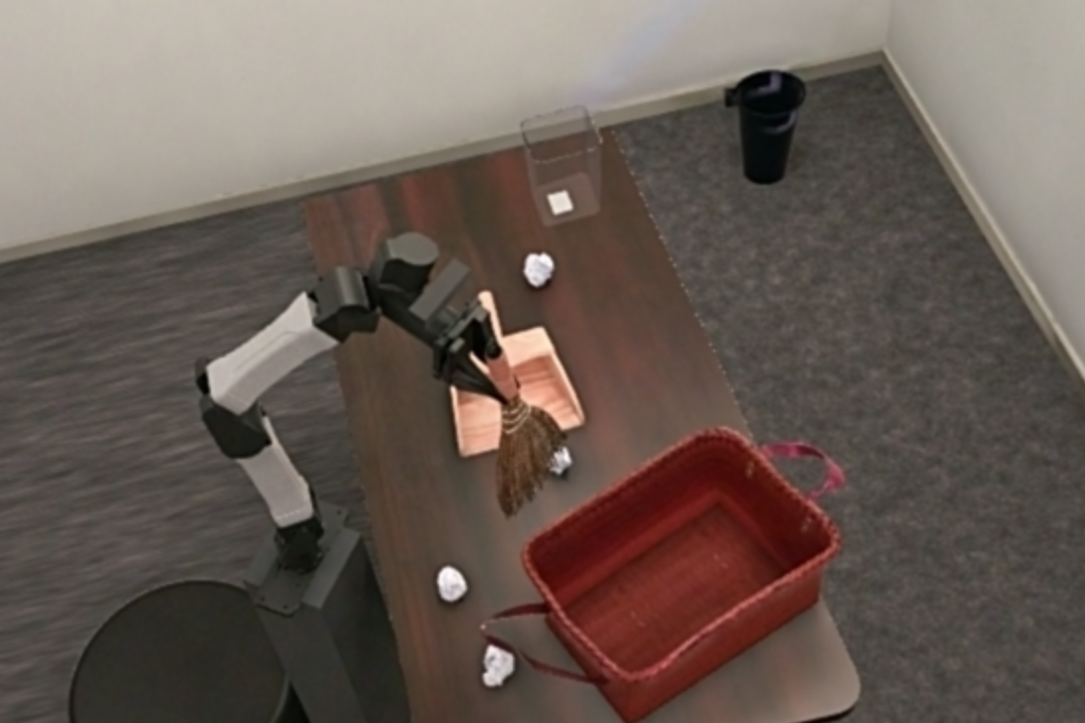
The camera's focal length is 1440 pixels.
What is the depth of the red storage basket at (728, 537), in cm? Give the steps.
True size ≈ 29.0 cm
Opposite edges: (614, 483), (732, 659)
Size in the image = √((732 − 614)² + (659 − 483)²) = 212 px
Distance from the camera = focal length × true size ÷ size in the image = 1440 × 29.0 ÷ 212 = 197.0 cm
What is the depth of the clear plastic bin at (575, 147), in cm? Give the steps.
True size ≈ 19.5 cm
Opposite edges: (557, 111), (575, 219)
Size in the image = √((575 − 557)² + (219 − 111)²) = 109 px
Distance from the camera = focal length × true size ÷ size in the image = 1440 × 19.5 ÷ 109 = 257.6 cm
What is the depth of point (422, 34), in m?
3.436
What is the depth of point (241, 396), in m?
1.869
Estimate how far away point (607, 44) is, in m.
3.543
